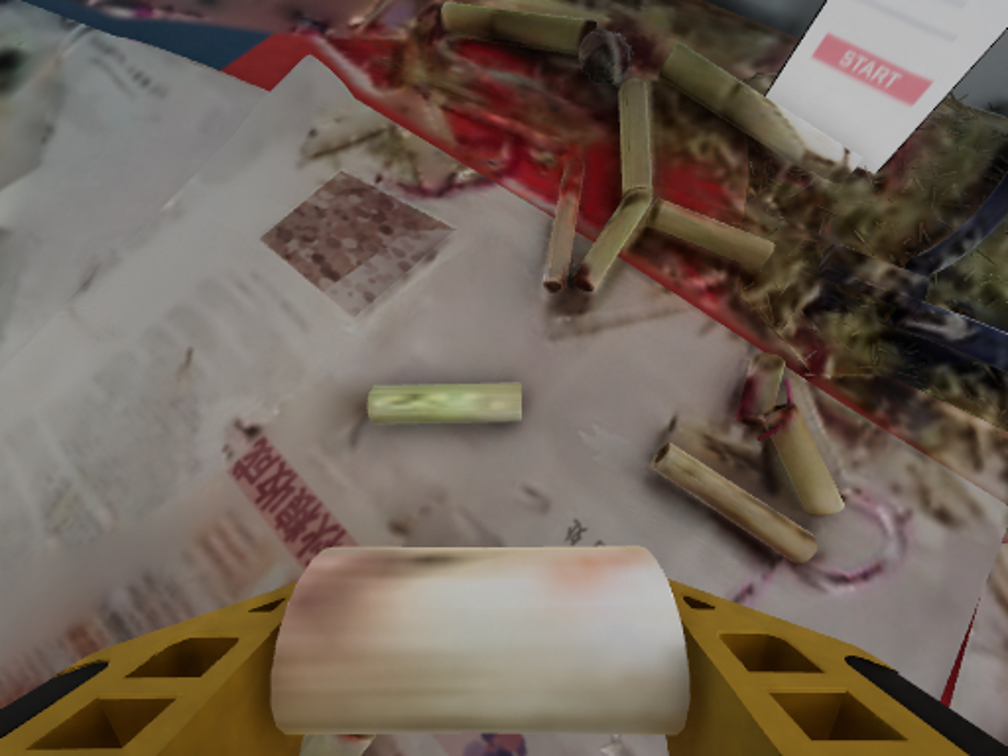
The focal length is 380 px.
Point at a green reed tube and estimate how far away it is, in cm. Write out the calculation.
Pixel: (459, 396)
Opposite edges: (368, 405), (521, 402)
Size in the image = sqrt((521 - 368)^2 + (405 - 402)^2) = 153 px
Actual size: about 6.7 cm
Depth = focal length * actual size / size in the image = 380 * 6.7 / 153 = 16.6 cm
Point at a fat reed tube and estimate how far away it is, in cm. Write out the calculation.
Pixel: (556, 662)
Opposite edges: (278, 639), (684, 639)
Size in the image = 684 - 278 = 406 px
Actual size: about 6.6 cm
Depth = focal length * actual size / size in the image = 380 * 6.6 / 406 = 6.2 cm
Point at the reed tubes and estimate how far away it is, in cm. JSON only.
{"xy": [802, 447], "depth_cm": 15.5}
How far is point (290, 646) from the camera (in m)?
0.061
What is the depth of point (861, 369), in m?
0.180
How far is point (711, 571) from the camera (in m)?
0.160
